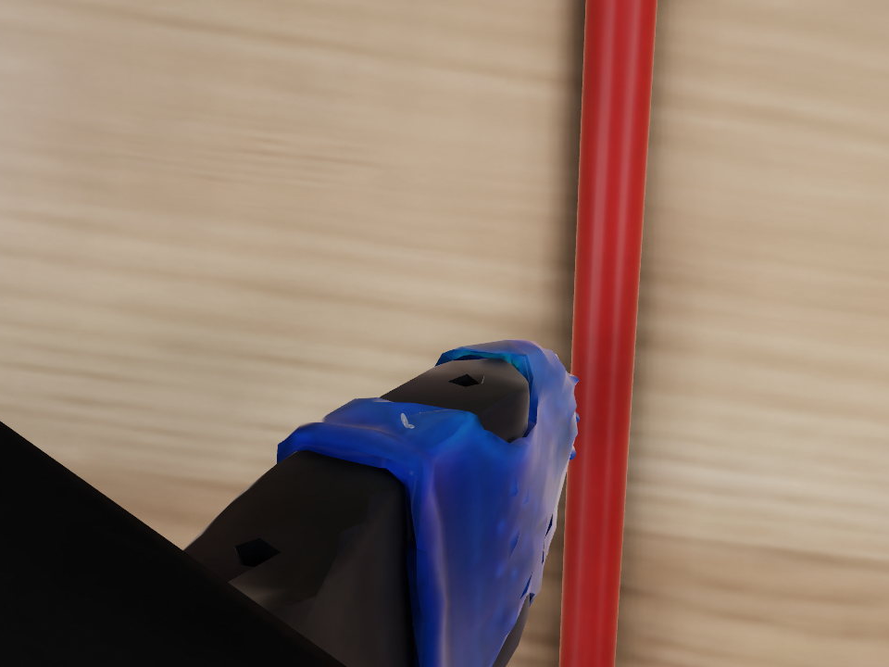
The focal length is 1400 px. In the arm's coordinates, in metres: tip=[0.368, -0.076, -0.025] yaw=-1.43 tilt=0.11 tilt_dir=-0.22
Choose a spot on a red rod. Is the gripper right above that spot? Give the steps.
Red rod: at (596, 275)
Going straight down, the gripper lands at: (707, 123)
Offset right in the picture ≈ -0.013 m
Offset up in the picture ≈ -0.016 m
Picture right, in the arm's axes = (cos(yaw), sin(yaw)) = (cos(-1.43), sin(-1.43)) = (0.140, -0.990)
Picture up, in the arm's axes = (-sin(yaw), cos(yaw)) = (0.990, 0.140)
Move = offset right * picture right + offset up * picture up = -0.013 * (0.140, -0.990) + (-0.016) * (0.990, 0.140) = (-0.018, 0.011) m
Target = tip + move = (0.368, -0.076) + (-0.018, 0.011) = (0.350, -0.065) m
Distance to move = sqrt((-0.018)^2 + 0.011^2) = 0.021 m
Lined up (within 0.02 m)? 0.021 >= 0.02, so no
